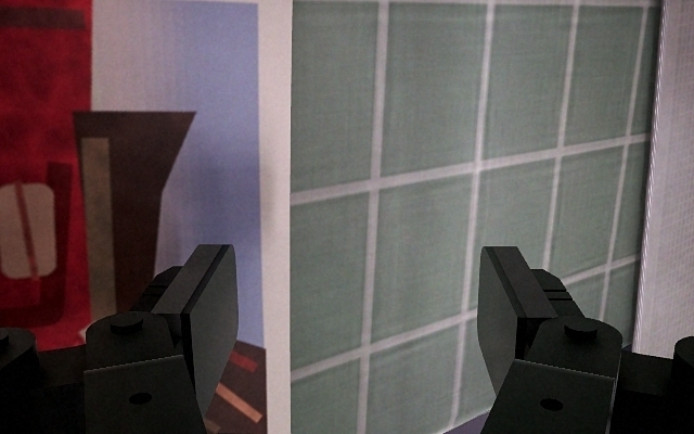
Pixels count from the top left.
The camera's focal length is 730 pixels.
How far forward until the jaws are level with the spot at pixel (658, 182)?
=> 0.133 metres or so.
How far forward until the jaws are level with the spot at pixel (498, 125)?
=> 0.077 metres or so.
How far forward until the jaws are level with the spot at pixel (243, 142)?
=> 0.020 metres or so.
By how much, and which way, is the spot at pixel (658, 182) off to the side of the gripper?
=> 0.112 metres to the right, approximately.
Sideways adjustment for the spot at pixel (498, 125)?
=> For the spot at pixel (498, 125): 0.040 metres to the right.
What translation, sideways and vertical only, points the jaws at the spot at pixel (243, 142)?
=> 0.026 metres to the left and 0.028 metres up, then it's aligned.
